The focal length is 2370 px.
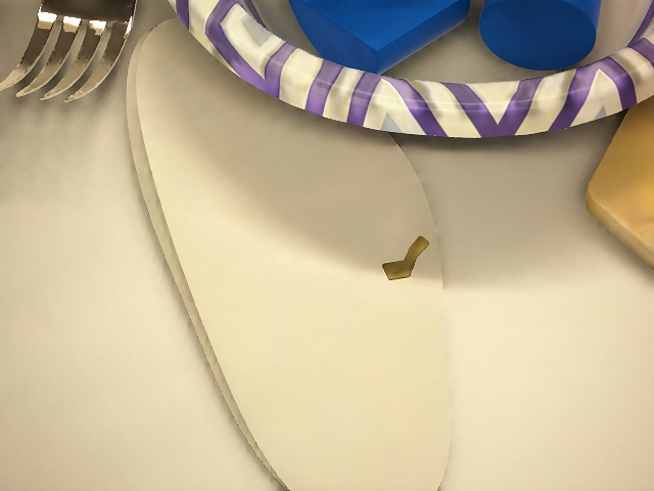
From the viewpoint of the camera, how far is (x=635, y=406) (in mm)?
527

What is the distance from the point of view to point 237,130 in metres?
0.57

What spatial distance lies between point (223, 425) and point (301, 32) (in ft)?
0.37

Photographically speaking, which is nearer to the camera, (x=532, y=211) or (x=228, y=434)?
(x=228, y=434)

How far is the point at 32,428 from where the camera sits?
0.53m

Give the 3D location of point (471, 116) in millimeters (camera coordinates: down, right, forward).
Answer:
(-29, 32, 529)

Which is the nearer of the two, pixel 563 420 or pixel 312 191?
pixel 563 420

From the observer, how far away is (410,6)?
1.863 ft

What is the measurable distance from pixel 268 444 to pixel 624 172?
0.11 meters

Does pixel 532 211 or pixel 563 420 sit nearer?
pixel 563 420

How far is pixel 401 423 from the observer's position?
523 mm

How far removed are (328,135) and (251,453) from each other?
0.09 m

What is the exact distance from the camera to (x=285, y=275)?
544 millimetres

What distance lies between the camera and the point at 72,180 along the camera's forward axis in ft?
1.86

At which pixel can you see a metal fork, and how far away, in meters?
(69, 14), 0.595 meters

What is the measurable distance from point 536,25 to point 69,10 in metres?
0.12

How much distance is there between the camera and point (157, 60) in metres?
0.58

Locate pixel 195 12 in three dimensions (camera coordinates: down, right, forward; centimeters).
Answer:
(-5.4, -3.0, 54.8)
